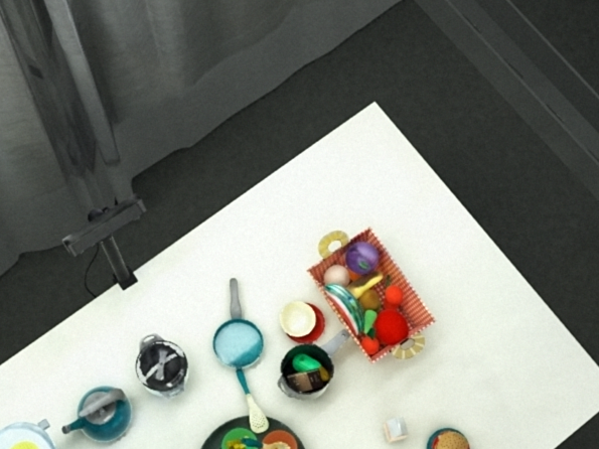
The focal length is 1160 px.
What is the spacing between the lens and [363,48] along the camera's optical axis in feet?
12.330

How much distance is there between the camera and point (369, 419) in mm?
2605

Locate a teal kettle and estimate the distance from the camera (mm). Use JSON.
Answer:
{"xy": [120, 423], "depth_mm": 2529}

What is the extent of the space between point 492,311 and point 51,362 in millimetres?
1015

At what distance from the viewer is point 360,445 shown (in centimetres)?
258.6

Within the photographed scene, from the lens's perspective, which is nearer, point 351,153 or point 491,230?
point 351,153

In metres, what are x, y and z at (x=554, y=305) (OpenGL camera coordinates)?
(0.779, -0.247, -3.517)

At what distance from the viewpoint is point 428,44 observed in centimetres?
377.3

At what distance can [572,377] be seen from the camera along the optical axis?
265.4 cm

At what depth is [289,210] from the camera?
9.029ft

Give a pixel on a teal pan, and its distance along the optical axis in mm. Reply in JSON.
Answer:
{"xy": [229, 347], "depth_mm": 2640}

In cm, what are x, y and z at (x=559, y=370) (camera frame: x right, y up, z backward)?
(60.2, -33.9, -265.7)

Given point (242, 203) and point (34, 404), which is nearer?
point (34, 404)

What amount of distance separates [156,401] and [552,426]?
899mm

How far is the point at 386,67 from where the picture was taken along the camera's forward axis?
374.1 centimetres

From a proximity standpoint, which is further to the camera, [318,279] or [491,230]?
[491,230]

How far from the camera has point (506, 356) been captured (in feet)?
8.737

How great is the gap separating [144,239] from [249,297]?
0.925 m

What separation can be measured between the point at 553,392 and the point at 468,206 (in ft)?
3.482
